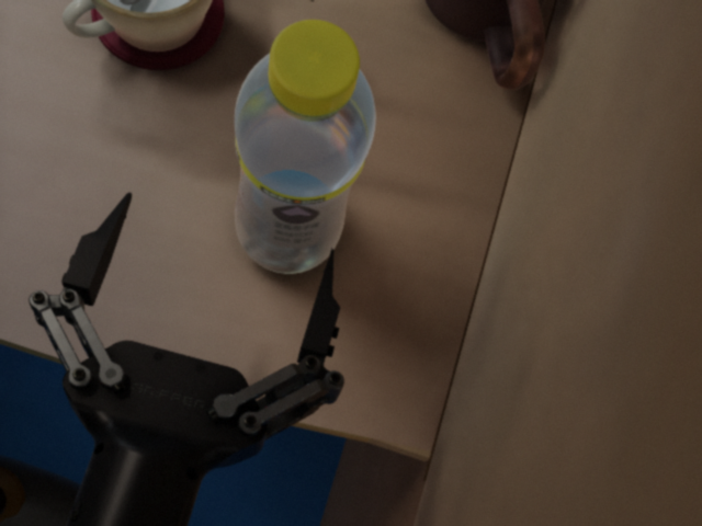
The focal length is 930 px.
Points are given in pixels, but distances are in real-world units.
Distance between the spot at (298, 65) and the spot at (332, 94) please
Answer:
2.0 cm
What is the depth separation between the clear bottle at (286, 147) and the spot at (501, 82), the farther of the two?
Answer:
20.6 cm
is the spot at (113, 444) behind the spot at (9, 478) depth-wise
Answer:
No
How far away from the viewer does the spot at (136, 372) sit?
Answer:
41.7 cm
